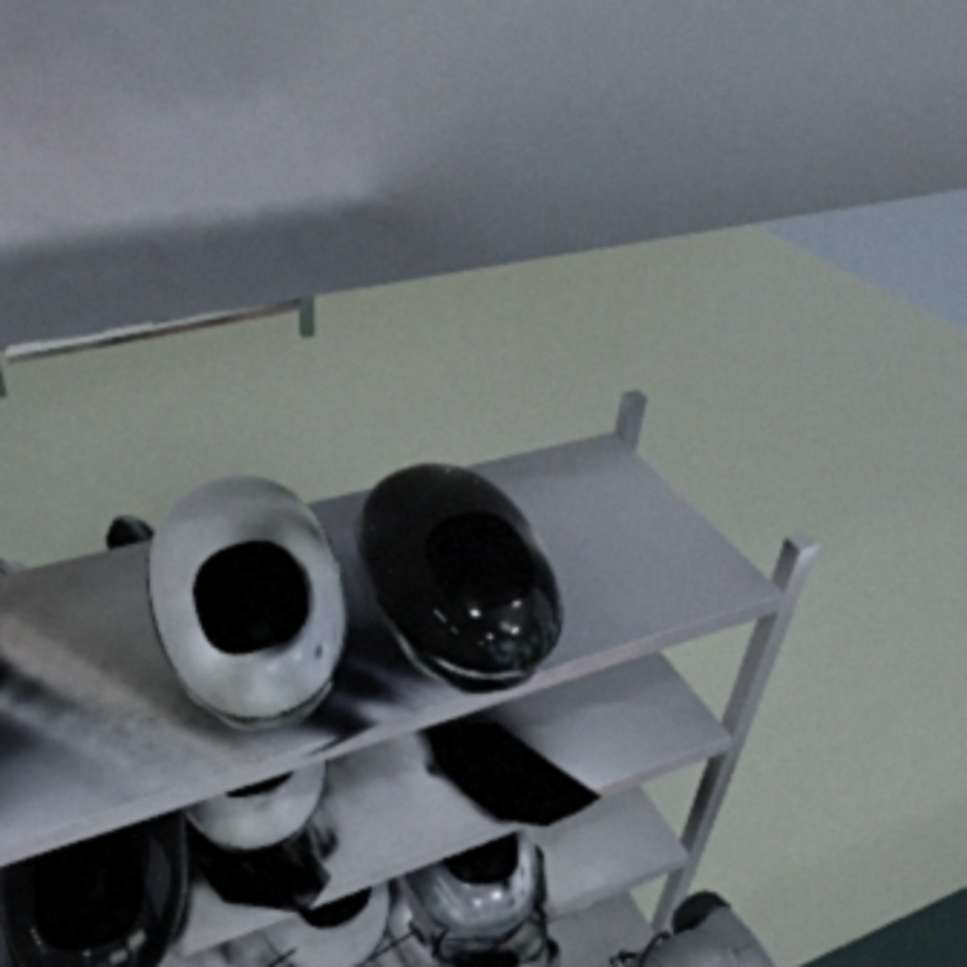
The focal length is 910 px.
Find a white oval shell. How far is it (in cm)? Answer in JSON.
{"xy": [240, 582], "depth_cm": 144.3}
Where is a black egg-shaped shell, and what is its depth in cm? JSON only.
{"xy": [470, 623], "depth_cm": 146.2}
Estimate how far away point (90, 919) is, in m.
1.474
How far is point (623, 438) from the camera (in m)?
2.157
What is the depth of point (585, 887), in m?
2.157
